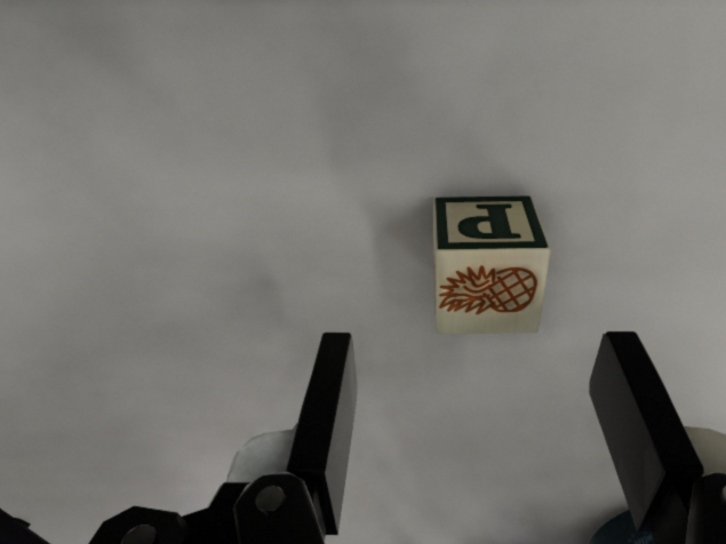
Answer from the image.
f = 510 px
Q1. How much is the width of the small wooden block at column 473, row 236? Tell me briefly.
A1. Approximately 3 cm.

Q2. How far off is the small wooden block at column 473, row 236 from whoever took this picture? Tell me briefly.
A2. 14 cm.

